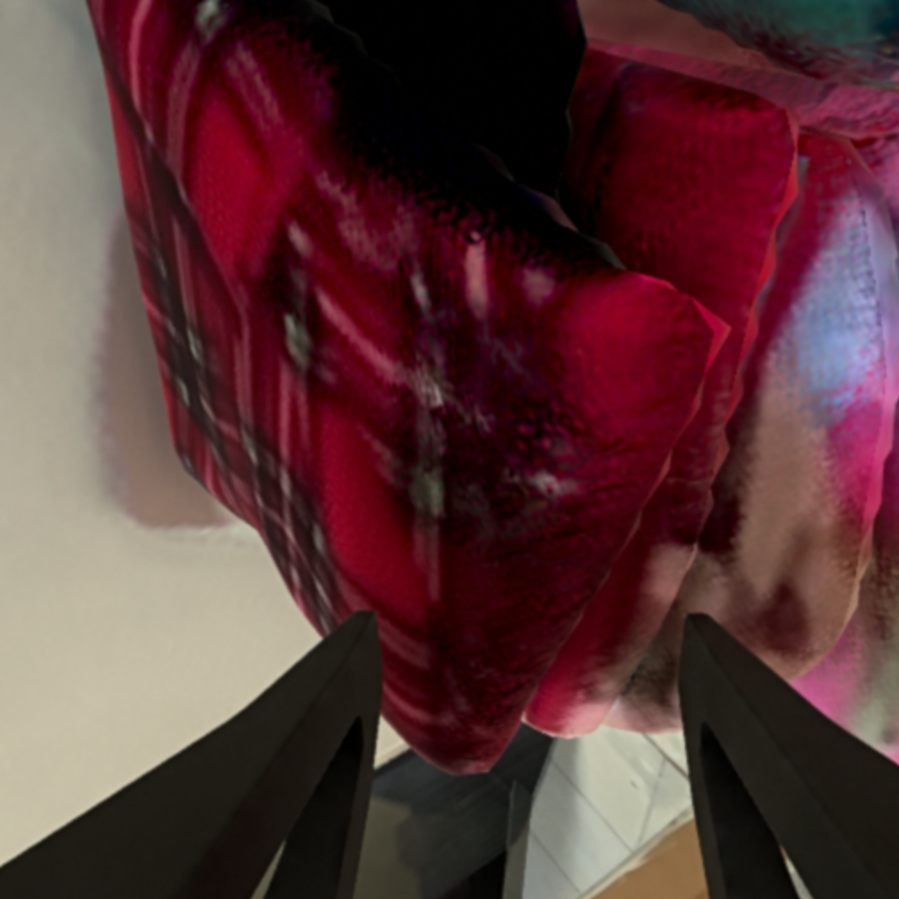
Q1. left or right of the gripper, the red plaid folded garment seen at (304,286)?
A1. Left for the red plaid folded garment seen at (304,286).

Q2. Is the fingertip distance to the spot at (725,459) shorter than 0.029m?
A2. no

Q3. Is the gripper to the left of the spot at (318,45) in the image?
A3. no

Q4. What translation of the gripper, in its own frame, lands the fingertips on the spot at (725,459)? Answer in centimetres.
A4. Measured from the fingertips in the gripper frame, the spot at (725,459) lies 3.3cm right, 1.4cm up and 3.2cm forward.

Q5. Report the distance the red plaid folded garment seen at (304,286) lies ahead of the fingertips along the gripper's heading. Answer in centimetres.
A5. 2.8cm ahead.

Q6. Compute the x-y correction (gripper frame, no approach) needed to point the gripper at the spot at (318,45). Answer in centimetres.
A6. In the end effector's frame, pointing the fingers straight at the spot at (318,45) calls for a shift of 3.1cm left and 7.6cm up.

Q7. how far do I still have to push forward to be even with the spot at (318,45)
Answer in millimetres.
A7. 36mm along the approach axis.

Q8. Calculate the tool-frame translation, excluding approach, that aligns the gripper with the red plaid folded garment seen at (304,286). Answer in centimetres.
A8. Aligning the claw with the red plaid folded garment seen at (304,286) in the gripper's own frame takes 3.5cm left and 4.4cm up.

